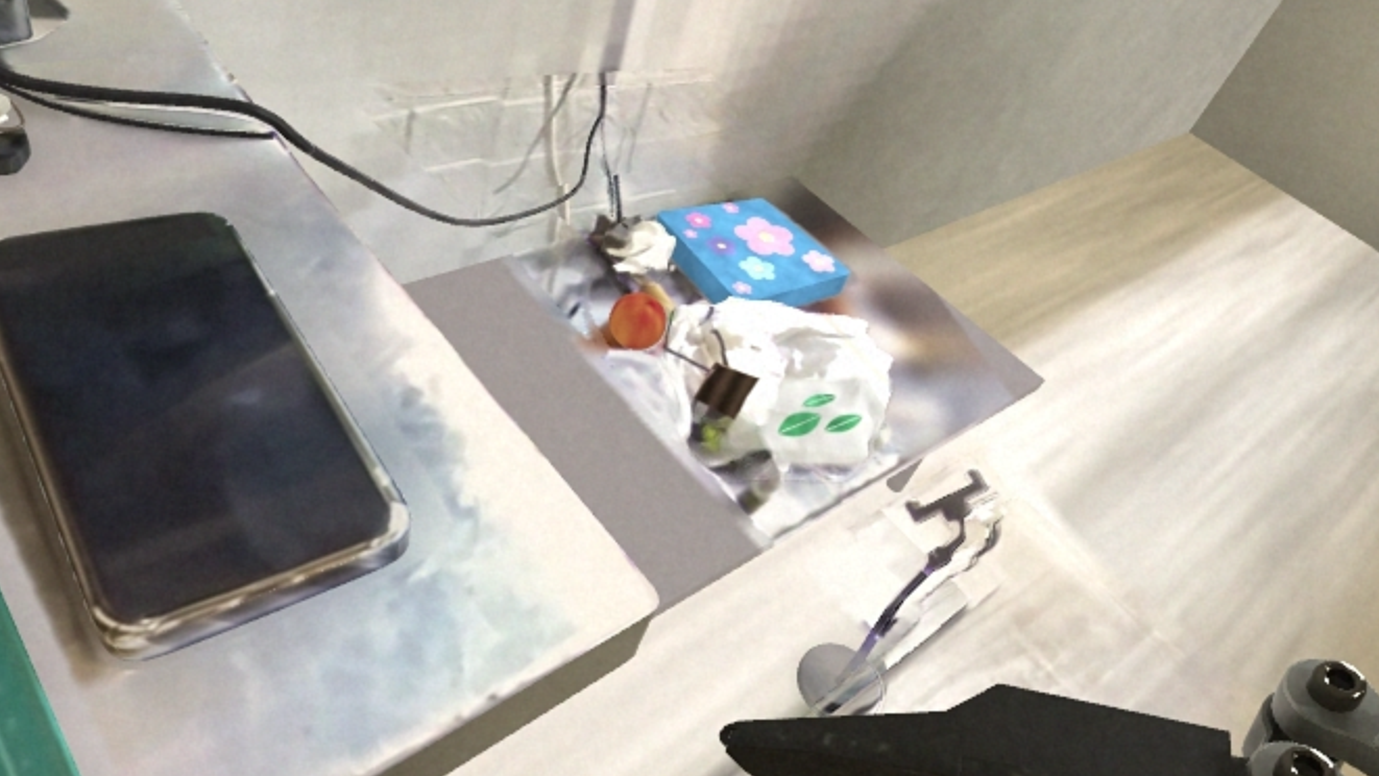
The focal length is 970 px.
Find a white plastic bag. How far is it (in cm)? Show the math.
Location: (764, 361)
Edges: (659, 389), (892, 389)
Span in the image = 892 - 659 = 233 px
Physical span: about 27.2 cm
Distance from the camera = focal length * physical span / span in the image = 970 * 27.2 / 233 = 113.2 cm
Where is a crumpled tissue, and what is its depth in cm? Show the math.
Location: (635, 265)
Edges: (603, 240), (665, 271)
Span in the image = sqrt((665 - 603)^2 + (271 - 240)^2) = 69 px
Physical span: about 8.6 cm
Distance from the camera = focal length * physical span / span in the image = 970 * 8.6 / 69 = 120.9 cm
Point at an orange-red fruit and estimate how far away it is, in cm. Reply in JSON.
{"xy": [641, 320], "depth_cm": 108.3}
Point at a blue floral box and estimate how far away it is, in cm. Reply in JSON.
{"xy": [718, 255], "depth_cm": 124.8}
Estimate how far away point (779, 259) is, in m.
1.278
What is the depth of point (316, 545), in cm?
26.2
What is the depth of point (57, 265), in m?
0.306
